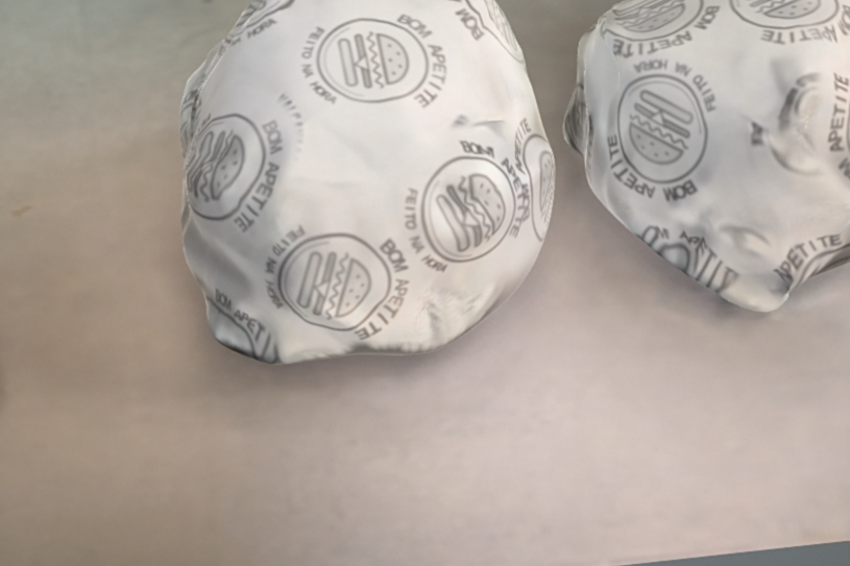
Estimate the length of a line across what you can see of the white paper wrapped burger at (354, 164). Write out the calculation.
Real span ≈ 11.9 cm
Edge pixels: (182, 166), (554, 162)
Span in pixels = √((554 − 182)² + (166 − 162)²) = 372 px
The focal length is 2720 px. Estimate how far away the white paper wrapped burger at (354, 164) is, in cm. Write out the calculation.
Distance from the camera = focal length × real span / span in pixels = 2720 × 11.9 / 372 = 87.0 cm
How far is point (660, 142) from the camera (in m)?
0.876
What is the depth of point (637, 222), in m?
0.893
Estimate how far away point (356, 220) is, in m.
0.833
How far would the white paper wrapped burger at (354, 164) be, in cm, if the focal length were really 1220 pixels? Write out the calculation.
Distance from the camera = focal length × real span / span in pixels = 1220 × 11.9 / 372 = 39.0 cm
